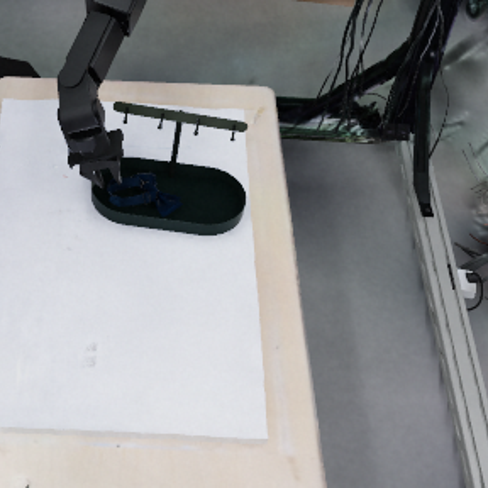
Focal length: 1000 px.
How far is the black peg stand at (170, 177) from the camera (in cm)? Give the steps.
Real size ≈ 22.4 cm
Edge pixels: (163, 230), (181, 110)
Apparent size = √((181 - 163)² + (230 - 110)²) = 121 px
Depth = focal length · real size / apparent size = 1000 · 22.4 / 121 = 185.1 cm
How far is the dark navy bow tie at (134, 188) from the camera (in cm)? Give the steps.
Real size ≈ 14.3 cm
Edge pixels: (108, 183), (179, 199)
Apparent size = √((179 - 108)² + (199 - 183)²) = 73 px
Depth = focal length · real size / apparent size = 1000 · 14.3 / 73 = 195.9 cm
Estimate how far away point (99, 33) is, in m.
1.759
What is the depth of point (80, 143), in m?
1.766
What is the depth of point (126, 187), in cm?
192.2
